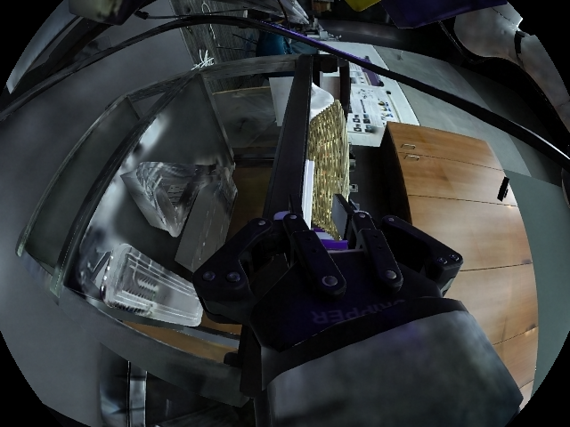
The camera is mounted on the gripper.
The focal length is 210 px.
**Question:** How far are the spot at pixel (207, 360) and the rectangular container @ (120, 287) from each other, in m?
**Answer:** Roughly 0.197 m

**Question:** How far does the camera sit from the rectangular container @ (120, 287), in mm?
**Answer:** Roughly 225 mm

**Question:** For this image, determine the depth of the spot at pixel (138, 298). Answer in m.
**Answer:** Roughly 0.258 m

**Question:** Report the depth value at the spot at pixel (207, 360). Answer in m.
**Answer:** Roughly 0.130 m

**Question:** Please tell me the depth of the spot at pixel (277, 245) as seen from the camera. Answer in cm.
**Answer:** Roughly 12.2 cm

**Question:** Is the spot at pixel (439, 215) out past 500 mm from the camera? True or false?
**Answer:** True

